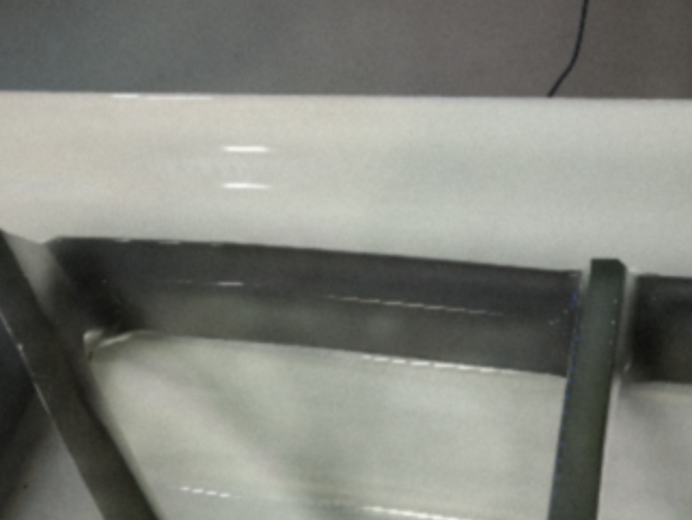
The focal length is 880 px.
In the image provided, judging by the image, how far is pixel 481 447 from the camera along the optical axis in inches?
6.46

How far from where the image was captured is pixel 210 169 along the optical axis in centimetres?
20.4

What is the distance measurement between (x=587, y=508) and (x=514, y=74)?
1467 mm

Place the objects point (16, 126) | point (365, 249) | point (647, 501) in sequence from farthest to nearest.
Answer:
point (16, 126)
point (365, 249)
point (647, 501)

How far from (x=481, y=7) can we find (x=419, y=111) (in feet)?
5.025

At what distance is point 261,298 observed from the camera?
6.80 inches

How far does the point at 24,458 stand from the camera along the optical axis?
180mm

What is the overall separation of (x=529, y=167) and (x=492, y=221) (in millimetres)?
14

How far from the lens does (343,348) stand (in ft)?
0.554

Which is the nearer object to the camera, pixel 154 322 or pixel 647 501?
pixel 647 501

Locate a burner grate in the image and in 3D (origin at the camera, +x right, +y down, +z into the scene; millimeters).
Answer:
(67,283), at (-55, 5, 180)

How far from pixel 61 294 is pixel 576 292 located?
9.6cm

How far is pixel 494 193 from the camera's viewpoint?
180mm

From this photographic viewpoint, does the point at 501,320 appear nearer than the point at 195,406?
Yes

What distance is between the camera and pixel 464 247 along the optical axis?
0.176 metres

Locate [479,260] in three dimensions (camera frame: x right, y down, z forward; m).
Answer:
(0.027, 0.000, 0.173)

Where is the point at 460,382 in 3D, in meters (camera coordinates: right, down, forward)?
(0.021, 0.023, 0.161)

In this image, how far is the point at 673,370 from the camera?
14.7 centimetres
